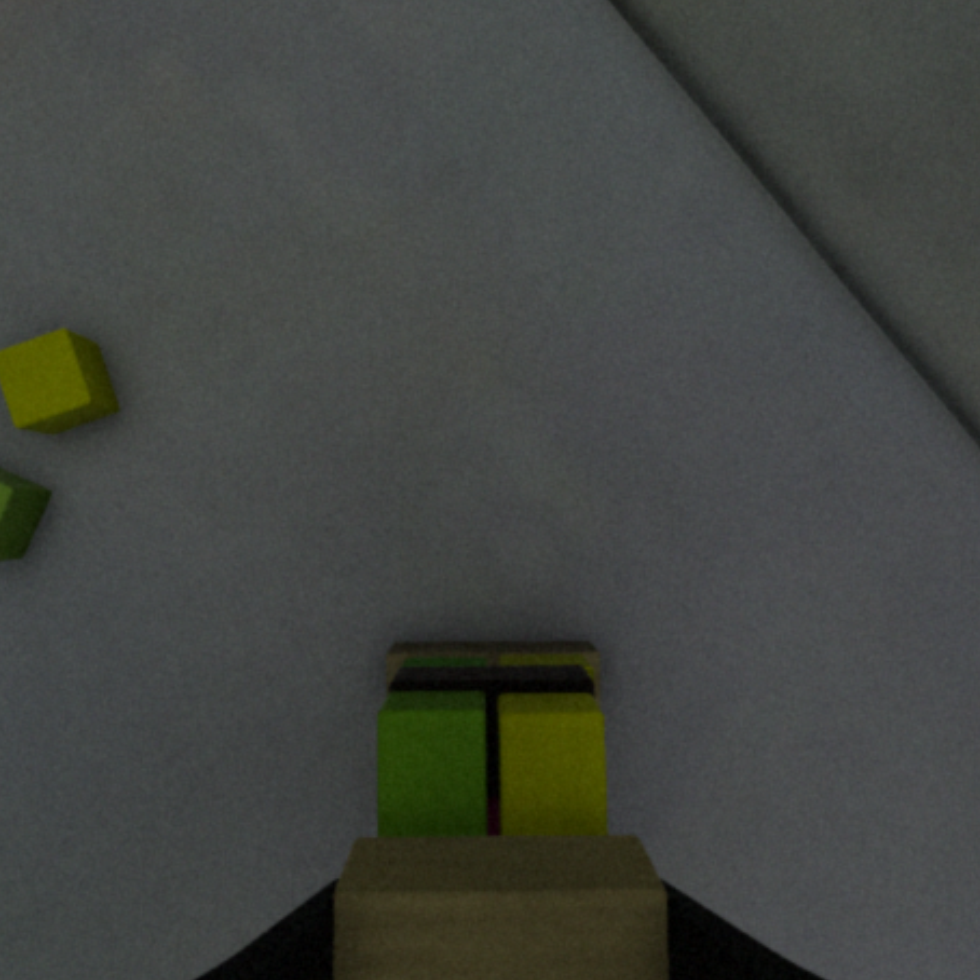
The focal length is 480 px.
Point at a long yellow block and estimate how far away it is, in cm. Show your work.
Location: (538, 778)
Endpoints: (499, 764), (606, 764)
Size in the image = 606 − 499 = 107 px
True size ≈ 2.6 cm
Depth = focal length × true size ÷ size in the image = 480 × 2.6 ÷ 107 = 11.7 cm
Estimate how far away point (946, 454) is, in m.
0.179
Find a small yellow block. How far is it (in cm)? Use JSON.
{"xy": [61, 359], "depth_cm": 16.7}
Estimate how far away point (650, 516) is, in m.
0.180
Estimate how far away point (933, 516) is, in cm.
17.9
